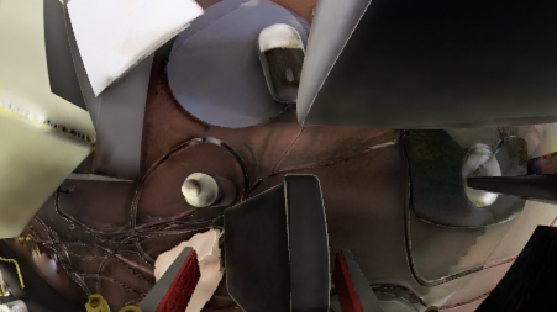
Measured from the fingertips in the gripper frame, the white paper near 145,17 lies 14.9 cm to the left, 19.9 cm up and 11.8 cm forward.
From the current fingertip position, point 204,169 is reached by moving 9.2 cm to the left, 1.1 cm up and 16.6 cm forward.
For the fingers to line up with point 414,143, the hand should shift 18.5 cm to the right.
